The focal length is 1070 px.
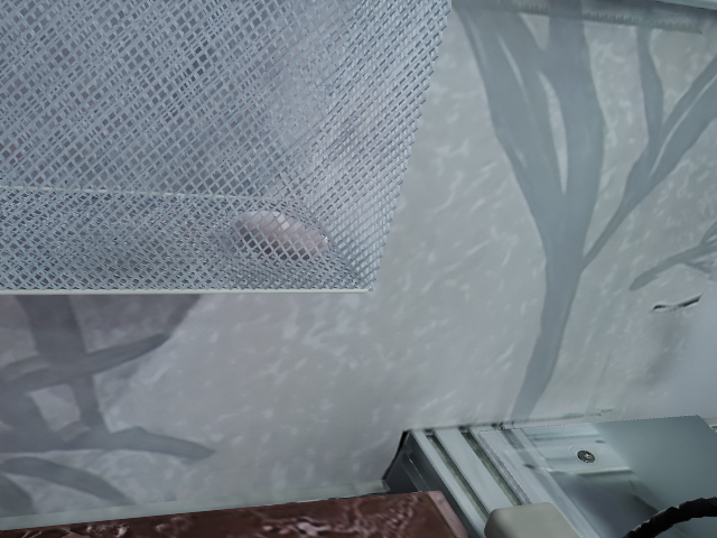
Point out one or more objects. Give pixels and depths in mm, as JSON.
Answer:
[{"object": "white mesh basket", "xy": [298, 287], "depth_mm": 519}]

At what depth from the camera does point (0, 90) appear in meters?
0.410

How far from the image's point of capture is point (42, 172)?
43.5 centimetres

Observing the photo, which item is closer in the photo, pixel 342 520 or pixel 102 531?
pixel 102 531

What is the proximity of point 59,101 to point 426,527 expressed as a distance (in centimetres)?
35.5

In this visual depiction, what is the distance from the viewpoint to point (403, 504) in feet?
2.321

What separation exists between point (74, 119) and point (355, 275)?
16.1 centimetres

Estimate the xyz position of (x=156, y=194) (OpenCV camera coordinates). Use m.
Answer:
(-0.109, -0.040, 0.577)

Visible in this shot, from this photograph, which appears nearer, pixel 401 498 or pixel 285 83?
pixel 285 83

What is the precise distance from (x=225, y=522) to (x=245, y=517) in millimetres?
14

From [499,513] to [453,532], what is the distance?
0.116ft

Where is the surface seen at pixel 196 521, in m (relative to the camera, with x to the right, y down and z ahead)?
(-0.098, 0.153, 0.647)

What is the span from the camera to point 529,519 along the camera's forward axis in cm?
67.9

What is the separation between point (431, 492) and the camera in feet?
2.383

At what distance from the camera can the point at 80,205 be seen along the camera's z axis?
1.477ft

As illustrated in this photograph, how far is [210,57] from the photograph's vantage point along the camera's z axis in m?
0.431

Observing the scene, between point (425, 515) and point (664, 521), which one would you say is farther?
point (425, 515)

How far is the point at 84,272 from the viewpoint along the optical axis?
0.471 m
